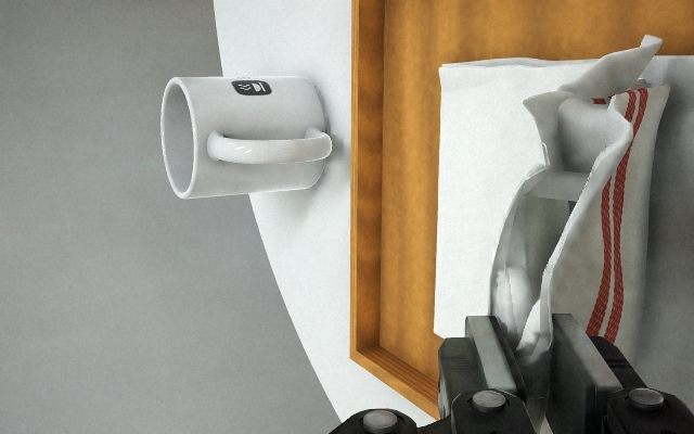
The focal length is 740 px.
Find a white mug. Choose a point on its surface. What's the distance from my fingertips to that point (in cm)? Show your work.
Where the fingertips would meet: at (515, 355), depth ~ 16.7 cm
White mug: at (251, 114), depth ~ 48.2 cm
Ahead = object depth - fingertip depth = 48.2 - 16.7 = 31.5 cm
Right of the fingertips ~ -10.1 cm
Down from the fingertips ~ -9.8 cm
Distance = sqrt(ahead**2 + right**2 + down**2) = sqrt(31.5**2 + (-10.1)**2 + (-9.8)**2) = 34.5 cm
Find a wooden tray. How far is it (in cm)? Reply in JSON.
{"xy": [415, 381], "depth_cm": 41.0}
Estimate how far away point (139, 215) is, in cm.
95.2
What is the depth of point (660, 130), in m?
0.258
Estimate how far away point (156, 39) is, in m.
1.229
